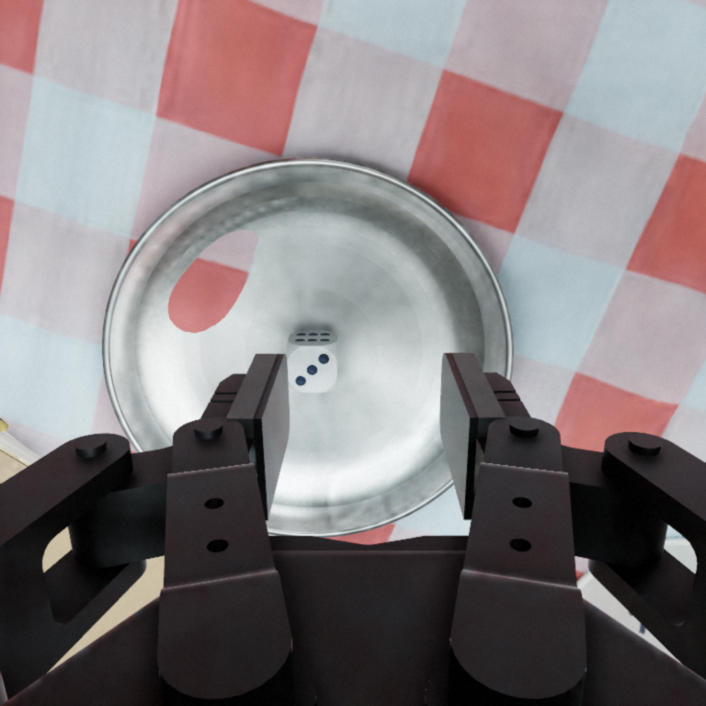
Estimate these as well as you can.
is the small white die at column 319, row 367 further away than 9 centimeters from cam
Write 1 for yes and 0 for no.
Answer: 1
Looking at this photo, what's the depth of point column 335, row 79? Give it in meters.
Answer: ~0.207 meters
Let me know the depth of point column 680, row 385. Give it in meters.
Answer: ~0.243 meters
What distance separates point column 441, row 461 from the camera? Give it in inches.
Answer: ~9.7 inches
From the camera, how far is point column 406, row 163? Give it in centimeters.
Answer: ~21.8 centimeters
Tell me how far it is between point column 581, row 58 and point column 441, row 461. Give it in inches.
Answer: ~5.6 inches
